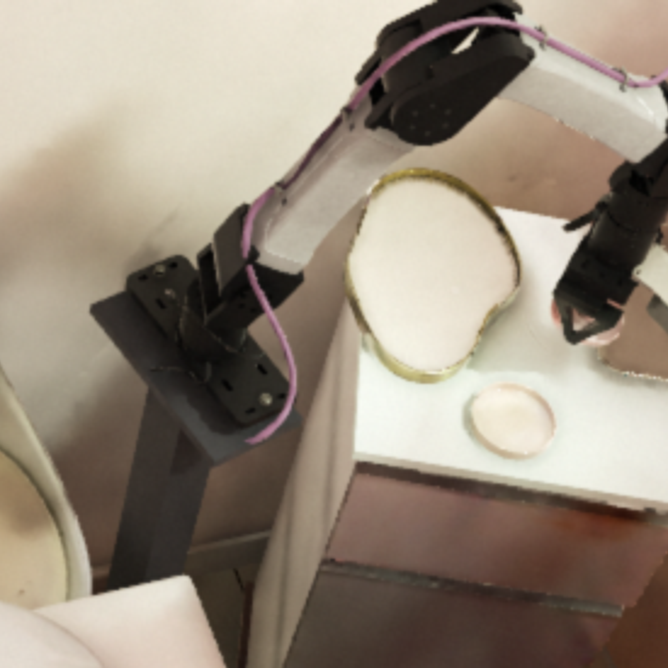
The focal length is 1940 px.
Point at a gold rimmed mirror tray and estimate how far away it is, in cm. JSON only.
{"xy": [414, 324], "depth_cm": 196.8}
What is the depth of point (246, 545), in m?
2.727
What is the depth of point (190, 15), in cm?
186.3
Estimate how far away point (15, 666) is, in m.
1.705
